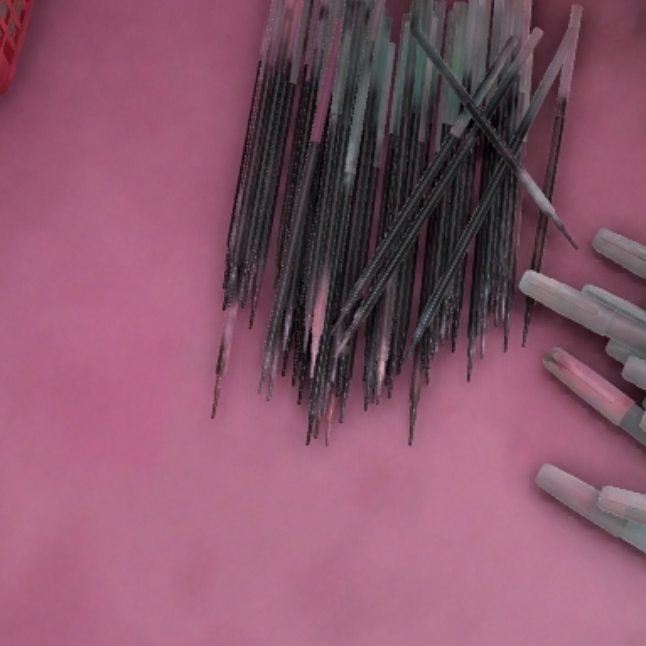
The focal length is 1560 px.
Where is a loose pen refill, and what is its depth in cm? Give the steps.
Position in the image: (383, 252)
Edges: (330, 334), (468, 111)
Span in the image = √((468 − 330)² + (334 − 111)²) = 262 px
Actual span ≈ 9.8 cm
Depth = focal length × actual span / span in the image = 1560 × 9.8 / 262 = 58.4 cm
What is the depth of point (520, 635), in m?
0.544
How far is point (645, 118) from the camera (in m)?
0.590
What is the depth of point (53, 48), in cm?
61.5
